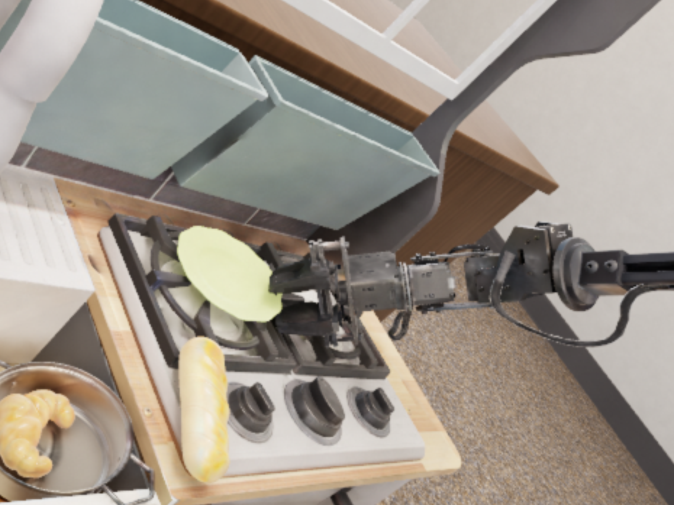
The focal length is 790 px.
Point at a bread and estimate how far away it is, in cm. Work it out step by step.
Pixel: (206, 408)
Opposite edges: (202, 337), (207, 482)
Span in pixels = √((207 - 202)² + (482 - 337)²) = 145 px
True span ≈ 9.8 cm
Depth = focal length · true span / span in pixels = 790 · 9.8 / 145 = 53.4 cm
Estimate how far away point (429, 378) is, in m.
2.136
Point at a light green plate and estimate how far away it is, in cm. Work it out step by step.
Pixel: (229, 268)
Opposite edges: (185, 230), (272, 316)
Span in pixels = √((272 - 185)² + (316 - 230)²) = 122 px
True span ≈ 9.8 cm
Depth = focal length · true span / span in pixels = 790 · 9.8 / 122 = 63.5 cm
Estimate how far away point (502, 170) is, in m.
1.213
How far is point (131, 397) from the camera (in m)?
0.524
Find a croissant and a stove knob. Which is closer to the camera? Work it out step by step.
Croissant: pixel (23, 433), depth ≈ 48.0 cm
Stove knob: pixel (370, 401), depth ≈ 67.0 cm
Depths: 48.0 < 67.0
Closer: croissant
